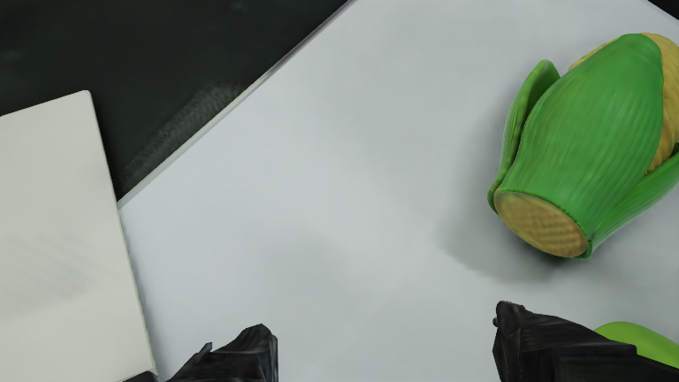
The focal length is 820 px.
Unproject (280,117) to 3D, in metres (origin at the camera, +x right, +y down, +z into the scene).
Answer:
(-0.019, -0.024, 0.267)

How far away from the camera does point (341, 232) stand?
0.819ft

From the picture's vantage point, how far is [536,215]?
0.743 ft

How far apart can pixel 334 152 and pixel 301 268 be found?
0.04 m

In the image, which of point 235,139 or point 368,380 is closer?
point 368,380

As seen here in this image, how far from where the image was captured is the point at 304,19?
0.29 meters

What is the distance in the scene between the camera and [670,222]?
251mm

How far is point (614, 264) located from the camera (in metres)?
0.24

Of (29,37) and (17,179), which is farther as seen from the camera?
(29,37)

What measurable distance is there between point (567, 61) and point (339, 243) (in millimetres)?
102

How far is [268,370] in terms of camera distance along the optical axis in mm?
131

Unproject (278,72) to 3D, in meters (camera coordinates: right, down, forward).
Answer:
(-0.020, -0.040, 0.275)

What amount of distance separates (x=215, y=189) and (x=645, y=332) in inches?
5.18

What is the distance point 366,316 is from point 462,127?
7.1 centimetres

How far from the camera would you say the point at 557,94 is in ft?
0.74

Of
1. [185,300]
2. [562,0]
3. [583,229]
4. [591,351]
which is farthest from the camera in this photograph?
[562,0]

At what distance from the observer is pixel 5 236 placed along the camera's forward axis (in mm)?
248
